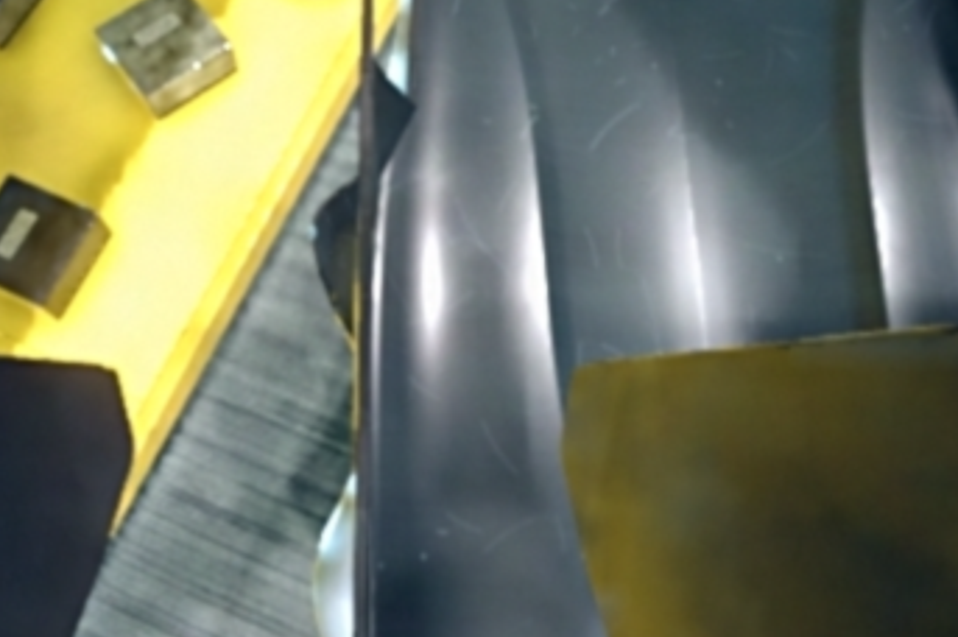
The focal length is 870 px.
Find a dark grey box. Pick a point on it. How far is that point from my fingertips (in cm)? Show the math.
Where the fingertips would meet: at (346, 404), depth ≈ 8.7 cm
Dark grey box: at (168, 71), depth ≈ 82.6 cm
Forward = object depth - fingertip depth = 82.6 - 8.7 = 73.9 cm
Right of the fingertips ≈ -19.8 cm
Down from the fingertips ≈ -23.7 cm
Total distance = √(forward² + right² + down²) = √(73.9² + (-19.8)² + (-23.7)²) = 80.1 cm
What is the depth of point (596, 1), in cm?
20.1
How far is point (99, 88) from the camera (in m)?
0.878
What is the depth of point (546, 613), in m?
0.153
